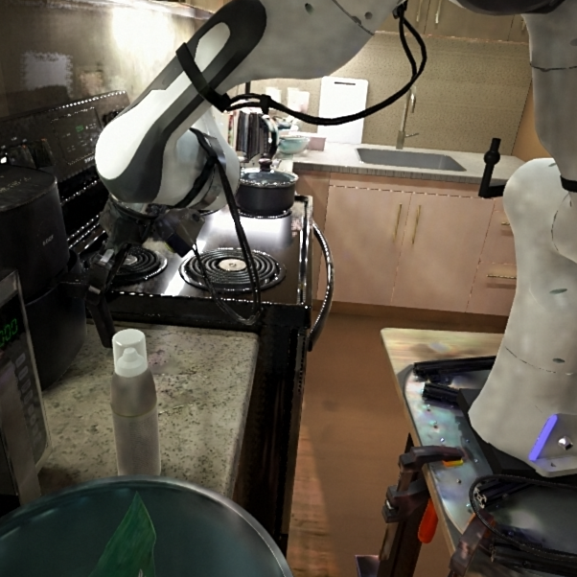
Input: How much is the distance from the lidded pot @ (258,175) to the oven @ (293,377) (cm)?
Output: Close to 63.2cm.
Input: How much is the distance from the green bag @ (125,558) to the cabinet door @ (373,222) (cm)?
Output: Close to 225.9cm.
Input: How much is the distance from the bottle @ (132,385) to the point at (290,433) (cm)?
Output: Close to 59.2cm.
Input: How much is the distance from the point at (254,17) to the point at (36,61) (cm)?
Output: Close to 96.8cm.
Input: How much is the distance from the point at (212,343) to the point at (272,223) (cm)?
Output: Close to 54.7cm.
